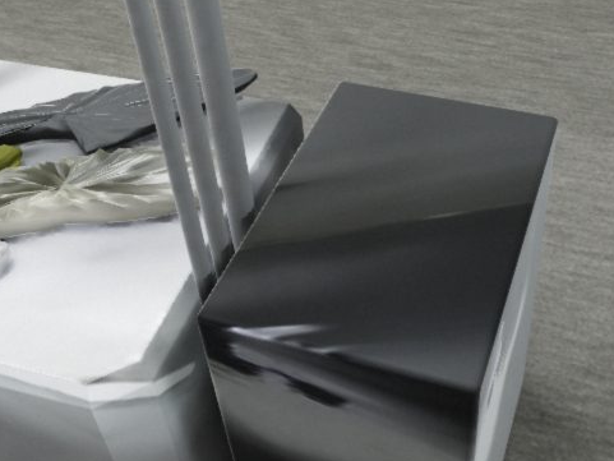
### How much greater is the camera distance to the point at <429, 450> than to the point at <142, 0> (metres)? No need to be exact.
0.19 meters

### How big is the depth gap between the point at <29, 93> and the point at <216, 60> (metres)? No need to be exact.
0.55 meters

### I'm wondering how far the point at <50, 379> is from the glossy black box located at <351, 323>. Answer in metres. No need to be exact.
0.41 meters

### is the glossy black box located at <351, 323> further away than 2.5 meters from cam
no

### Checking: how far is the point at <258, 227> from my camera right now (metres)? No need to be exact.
1.17 meters

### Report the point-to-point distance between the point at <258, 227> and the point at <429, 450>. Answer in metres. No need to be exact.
0.36 meters

